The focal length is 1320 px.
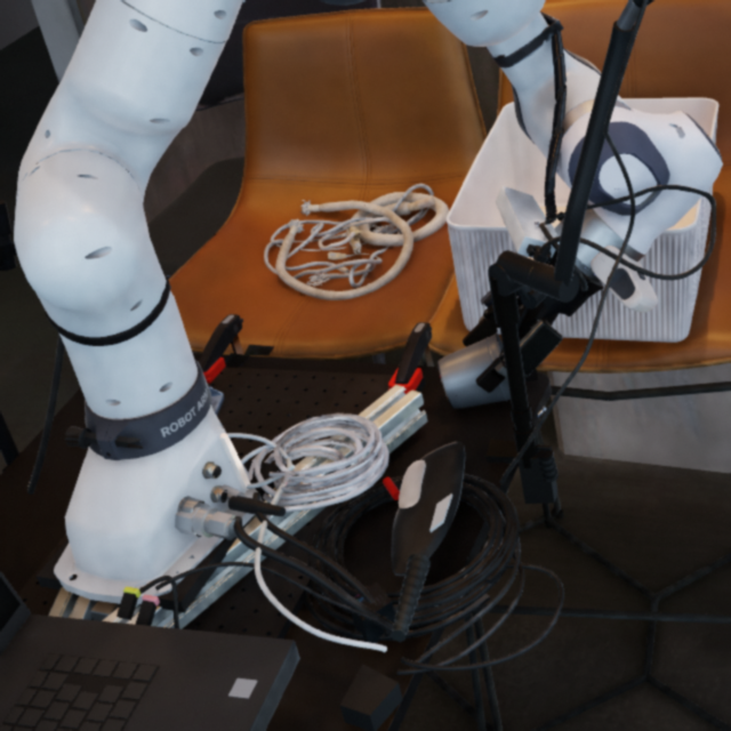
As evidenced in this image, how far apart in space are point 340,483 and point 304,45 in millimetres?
939

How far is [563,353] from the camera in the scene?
1.62 metres

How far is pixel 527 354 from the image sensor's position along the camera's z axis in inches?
54.04

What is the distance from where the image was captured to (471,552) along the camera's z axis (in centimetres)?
127.8

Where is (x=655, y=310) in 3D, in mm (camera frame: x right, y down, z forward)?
(338, -65, 1538)

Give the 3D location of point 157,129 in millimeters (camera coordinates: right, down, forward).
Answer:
(-176, -199, 1109)

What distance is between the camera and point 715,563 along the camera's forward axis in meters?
2.23

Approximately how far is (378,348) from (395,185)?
421mm

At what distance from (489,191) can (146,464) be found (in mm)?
713

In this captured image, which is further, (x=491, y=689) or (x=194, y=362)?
(x=491, y=689)

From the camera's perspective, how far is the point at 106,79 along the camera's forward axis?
42.00 inches

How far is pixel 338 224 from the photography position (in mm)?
2045

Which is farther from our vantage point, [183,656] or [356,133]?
[356,133]

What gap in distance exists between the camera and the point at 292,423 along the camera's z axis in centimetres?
150.3

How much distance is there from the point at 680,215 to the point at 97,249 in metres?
0.61

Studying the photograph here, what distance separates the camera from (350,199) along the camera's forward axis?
81.28 inches

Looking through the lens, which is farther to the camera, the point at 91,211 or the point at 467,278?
the point at 467,278
